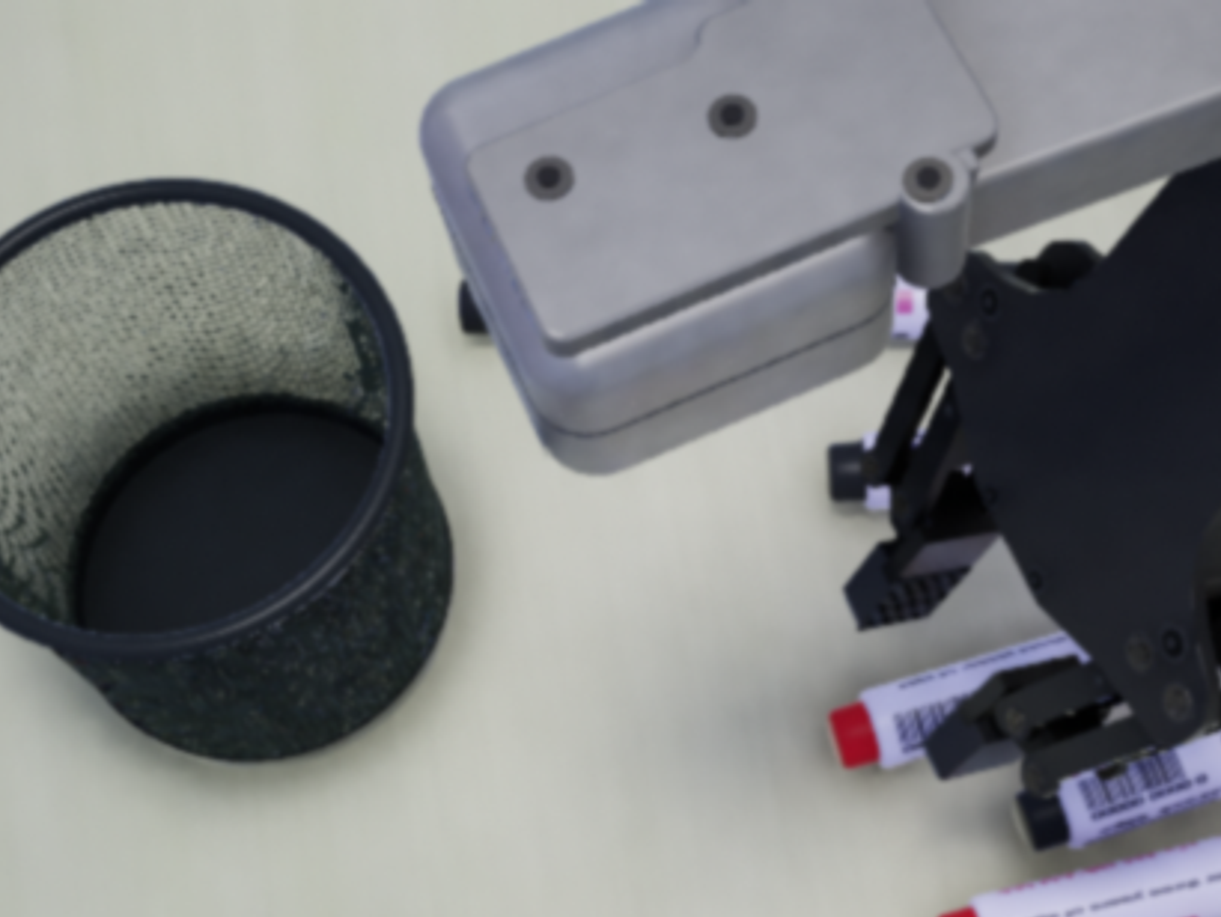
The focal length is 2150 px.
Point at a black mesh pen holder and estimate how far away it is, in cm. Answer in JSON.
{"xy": [302, 561], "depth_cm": 47.5}
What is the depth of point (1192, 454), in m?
0.313
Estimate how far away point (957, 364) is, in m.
0.356
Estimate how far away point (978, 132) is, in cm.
21.7
